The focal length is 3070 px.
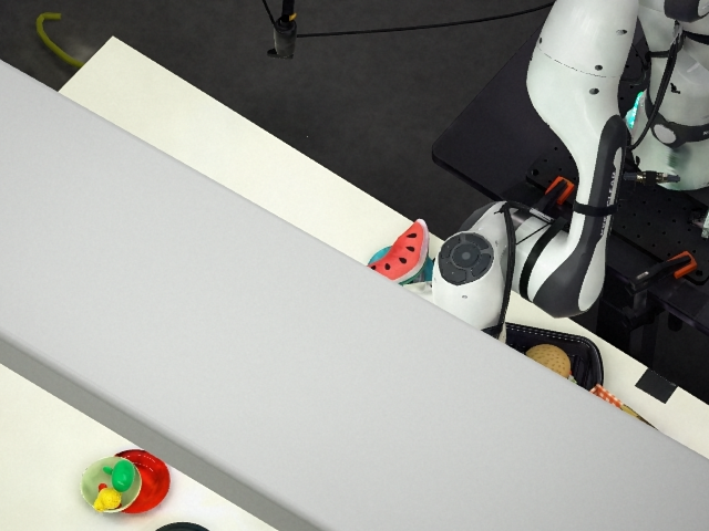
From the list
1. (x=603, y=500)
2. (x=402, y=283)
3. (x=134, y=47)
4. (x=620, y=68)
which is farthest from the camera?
(x=134, y=47)

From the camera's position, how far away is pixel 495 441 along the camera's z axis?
2387 millimetres

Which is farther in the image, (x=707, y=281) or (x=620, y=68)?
(x=707, y=281)

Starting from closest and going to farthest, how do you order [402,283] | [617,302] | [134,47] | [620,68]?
[620,68] < [402,283] < [617,302] < [134,47]

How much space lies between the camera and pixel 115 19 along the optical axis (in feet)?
18.109

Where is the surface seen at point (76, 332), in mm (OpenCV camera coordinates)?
(-220, 53, 2442)

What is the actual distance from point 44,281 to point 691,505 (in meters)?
0.547

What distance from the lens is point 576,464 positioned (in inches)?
93.54

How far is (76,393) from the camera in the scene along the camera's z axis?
2.436 meters

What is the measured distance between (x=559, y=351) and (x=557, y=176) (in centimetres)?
30.7

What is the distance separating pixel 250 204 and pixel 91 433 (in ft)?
5.622

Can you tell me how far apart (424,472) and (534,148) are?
206.1 cm

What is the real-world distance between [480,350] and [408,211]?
2.869 meters

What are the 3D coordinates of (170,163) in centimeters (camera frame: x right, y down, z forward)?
(-15.2, -8.4, 252.8)

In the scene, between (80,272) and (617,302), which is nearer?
(80,272)

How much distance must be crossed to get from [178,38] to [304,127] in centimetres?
29.9

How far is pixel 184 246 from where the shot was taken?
8.152 ft

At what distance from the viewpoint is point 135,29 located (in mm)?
5507

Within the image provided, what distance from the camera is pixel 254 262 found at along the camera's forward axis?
8.123ft

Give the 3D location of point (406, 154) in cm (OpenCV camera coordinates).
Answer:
(9.0, -19.4, 536.0)

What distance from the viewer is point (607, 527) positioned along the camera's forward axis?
7.699 ft

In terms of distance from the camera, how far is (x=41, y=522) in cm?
410.3

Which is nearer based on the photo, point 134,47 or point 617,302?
point 617,302
